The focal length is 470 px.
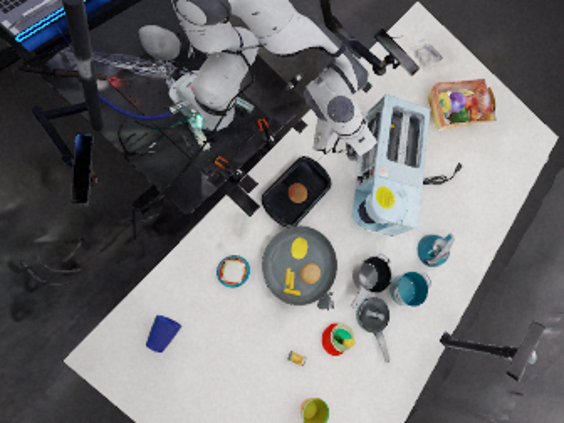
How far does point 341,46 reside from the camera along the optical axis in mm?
1120

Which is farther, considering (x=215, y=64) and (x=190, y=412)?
(x=190, y=412)

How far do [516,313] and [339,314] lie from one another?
1.152 meters

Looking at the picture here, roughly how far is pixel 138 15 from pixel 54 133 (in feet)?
1.939

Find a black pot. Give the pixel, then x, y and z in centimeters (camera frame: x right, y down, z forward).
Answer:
[368,277], at (30.7, 22.1, 165.6)

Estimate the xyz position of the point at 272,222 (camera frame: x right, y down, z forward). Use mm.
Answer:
(-19, 27, 1619)

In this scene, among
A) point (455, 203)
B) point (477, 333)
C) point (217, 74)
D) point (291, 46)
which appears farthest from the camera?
point (477, 333)

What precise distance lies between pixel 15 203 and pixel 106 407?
0.892 metres

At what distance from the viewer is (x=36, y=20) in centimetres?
150.6

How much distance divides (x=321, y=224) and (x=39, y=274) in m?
1.205

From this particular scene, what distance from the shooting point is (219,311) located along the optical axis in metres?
1.532

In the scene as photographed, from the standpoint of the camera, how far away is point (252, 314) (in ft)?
5.091

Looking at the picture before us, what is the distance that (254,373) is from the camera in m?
1.522

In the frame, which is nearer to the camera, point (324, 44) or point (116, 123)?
point (324, 44)

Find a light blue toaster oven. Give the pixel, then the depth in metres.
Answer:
(395, 192), 1.512 metres

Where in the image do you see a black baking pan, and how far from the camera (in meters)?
[314,173], 1.684 meters

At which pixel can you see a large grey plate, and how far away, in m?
(318, 240), 1.632 m

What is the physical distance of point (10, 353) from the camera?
2070 millimetres

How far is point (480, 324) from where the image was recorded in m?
2.440

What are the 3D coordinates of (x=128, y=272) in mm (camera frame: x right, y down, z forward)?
(-629, 240, 2208)

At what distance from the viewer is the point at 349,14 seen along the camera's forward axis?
2740 millimetres
